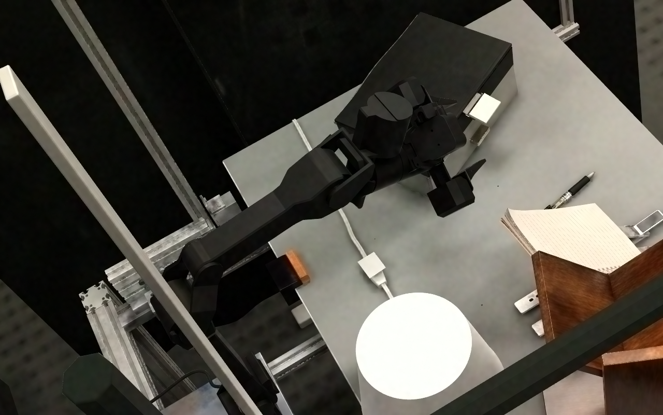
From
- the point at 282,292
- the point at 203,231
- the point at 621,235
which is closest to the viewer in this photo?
the point at 621,235

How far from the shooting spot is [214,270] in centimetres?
124.7

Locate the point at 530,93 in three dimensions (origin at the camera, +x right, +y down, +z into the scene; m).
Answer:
(0.334, -0.191, 1.718)

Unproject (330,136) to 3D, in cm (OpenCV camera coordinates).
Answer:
(-0.2, -8.9, 128.7)

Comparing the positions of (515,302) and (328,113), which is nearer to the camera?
(515,302)

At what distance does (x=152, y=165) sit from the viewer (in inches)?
81.50

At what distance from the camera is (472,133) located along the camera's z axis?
1648 mm

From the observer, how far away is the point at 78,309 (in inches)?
91.09

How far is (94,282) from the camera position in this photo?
88.97 inches

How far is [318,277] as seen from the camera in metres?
1.623

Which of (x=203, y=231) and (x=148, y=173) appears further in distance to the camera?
(x=148, y=173)

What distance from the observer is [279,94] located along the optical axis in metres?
1.865

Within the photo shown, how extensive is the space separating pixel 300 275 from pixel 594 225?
45.8 centimetres

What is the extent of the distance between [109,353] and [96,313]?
0.280 ft

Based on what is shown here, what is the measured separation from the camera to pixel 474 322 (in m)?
1.512

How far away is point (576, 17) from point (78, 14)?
105.6cm

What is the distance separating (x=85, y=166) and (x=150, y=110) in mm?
175
